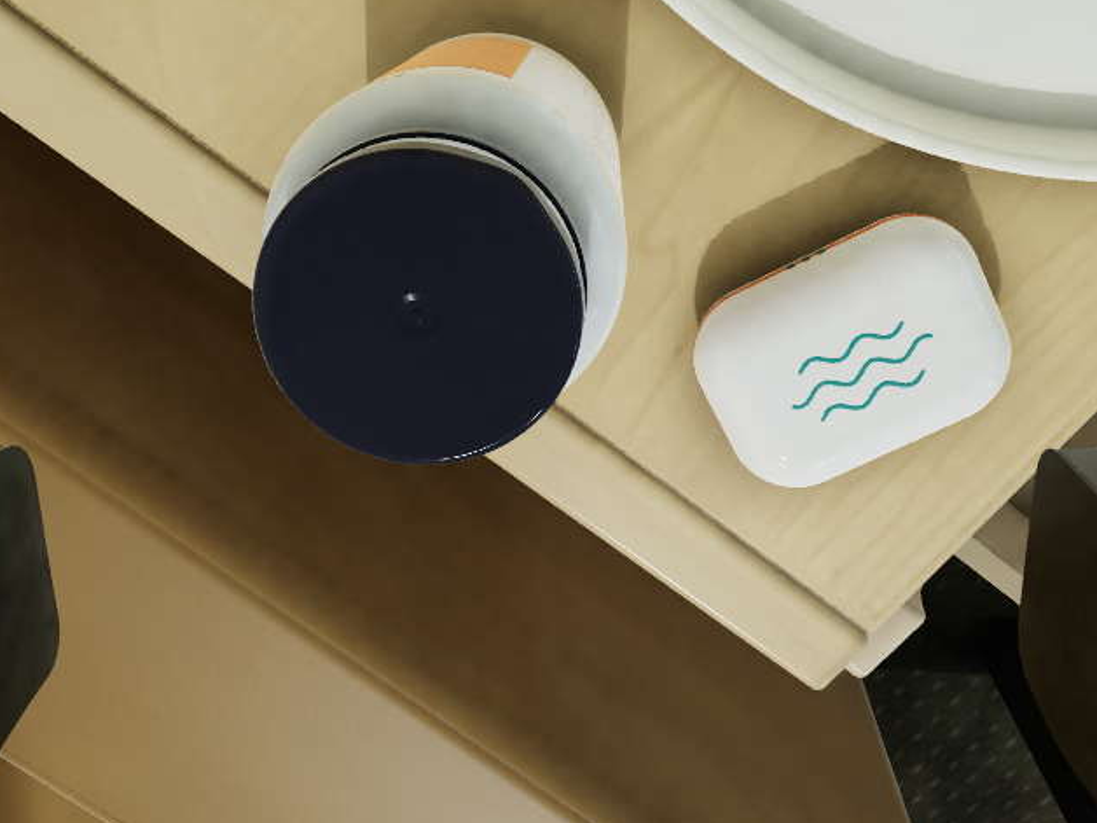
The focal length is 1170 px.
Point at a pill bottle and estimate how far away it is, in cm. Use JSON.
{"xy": [441, 290], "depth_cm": 13.6}
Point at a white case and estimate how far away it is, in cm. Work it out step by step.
Location: (837, 318)
Edge pixels: (717, 417), (988, 287)
Span in the image = sqrt((988 - 717)^2 + (417 - 287)^2) = 301 px
Actual span: about 5.8 cm
Distance = focal length * actual span / span in the image = 1170 * 5.8 / 301 = 22.5 cm
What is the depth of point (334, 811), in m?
0.331
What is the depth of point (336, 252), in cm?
13.4
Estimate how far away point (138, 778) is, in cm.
33.0
